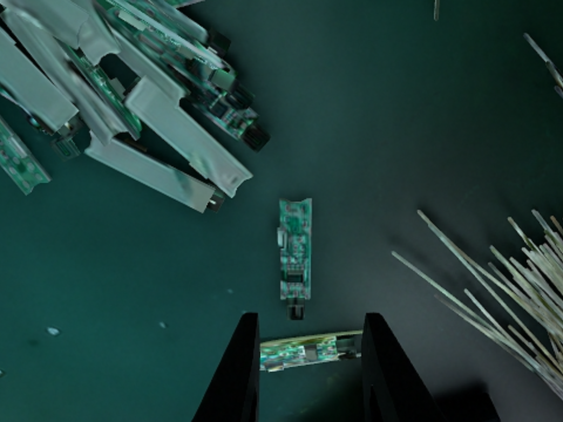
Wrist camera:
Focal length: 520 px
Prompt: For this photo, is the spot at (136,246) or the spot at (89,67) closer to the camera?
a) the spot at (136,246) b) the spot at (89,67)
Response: b

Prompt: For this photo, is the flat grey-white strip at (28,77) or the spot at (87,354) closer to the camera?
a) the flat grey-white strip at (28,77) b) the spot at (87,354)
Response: a

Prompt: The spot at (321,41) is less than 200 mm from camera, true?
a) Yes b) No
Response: a

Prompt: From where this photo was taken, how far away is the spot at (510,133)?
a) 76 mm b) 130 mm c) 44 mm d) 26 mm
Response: b

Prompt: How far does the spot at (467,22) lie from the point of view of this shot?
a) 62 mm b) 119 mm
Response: b

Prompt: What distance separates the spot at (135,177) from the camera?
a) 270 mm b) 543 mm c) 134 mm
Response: c

